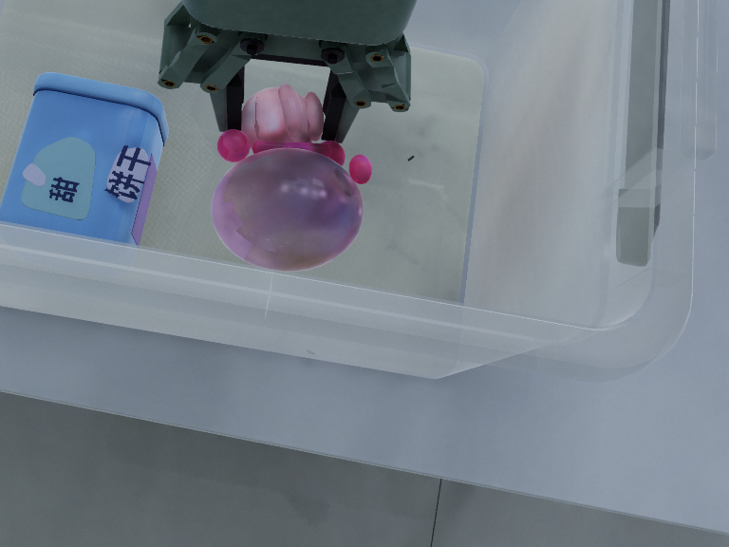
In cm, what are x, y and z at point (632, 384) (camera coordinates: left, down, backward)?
(-17.3, 7.1, -50.7)

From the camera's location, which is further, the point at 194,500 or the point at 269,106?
the point at 194,500

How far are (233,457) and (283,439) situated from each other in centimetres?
73.7

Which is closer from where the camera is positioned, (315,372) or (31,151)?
(31,151)

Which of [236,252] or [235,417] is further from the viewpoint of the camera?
[235,417]

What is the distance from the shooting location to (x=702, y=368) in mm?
516

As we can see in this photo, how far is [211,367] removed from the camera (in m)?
0.47

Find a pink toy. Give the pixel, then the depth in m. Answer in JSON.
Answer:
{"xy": [271, 224], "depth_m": 0.383}

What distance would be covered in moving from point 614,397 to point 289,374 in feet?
0.68

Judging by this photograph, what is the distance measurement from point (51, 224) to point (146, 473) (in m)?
0.80

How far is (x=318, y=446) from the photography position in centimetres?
47.0

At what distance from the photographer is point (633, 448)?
0.49 metres

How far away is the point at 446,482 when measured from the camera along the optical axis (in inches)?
47.25

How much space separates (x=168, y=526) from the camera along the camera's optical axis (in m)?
1.13

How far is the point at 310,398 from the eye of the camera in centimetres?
47.7

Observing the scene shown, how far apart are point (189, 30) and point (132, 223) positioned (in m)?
0.12

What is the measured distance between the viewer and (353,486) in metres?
1.18

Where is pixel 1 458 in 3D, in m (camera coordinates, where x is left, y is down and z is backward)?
(0.520, 0.265, -1.127)
